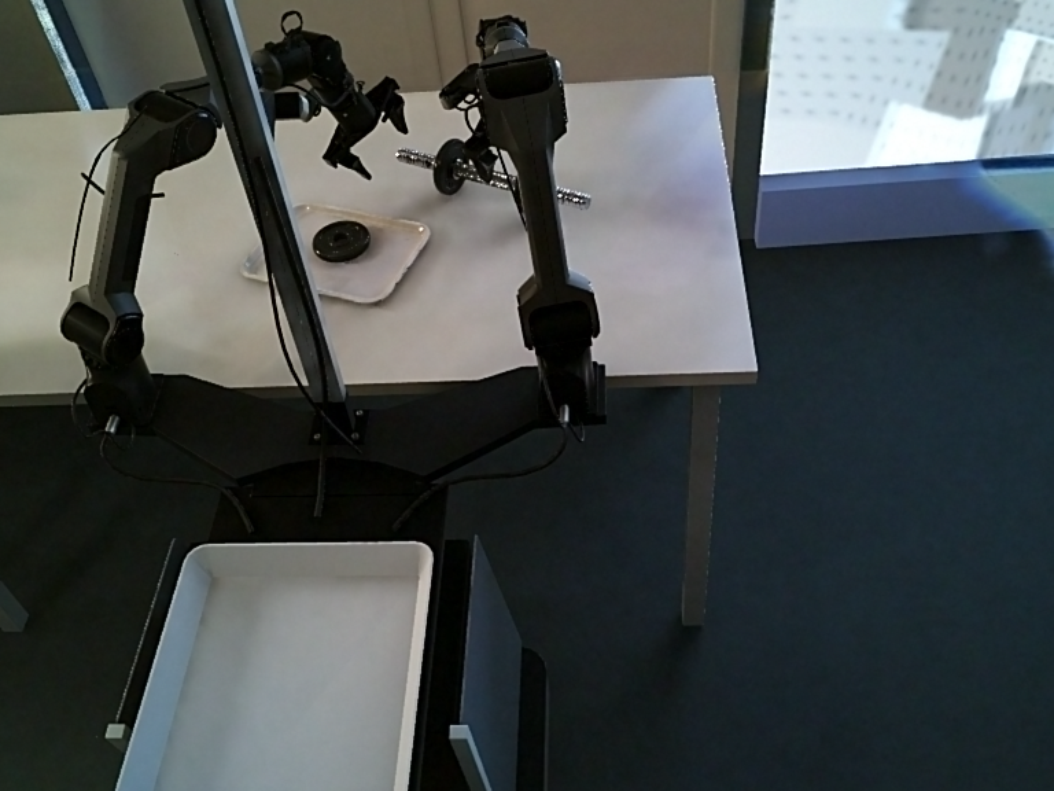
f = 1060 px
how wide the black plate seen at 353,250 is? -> ~0.3 ft
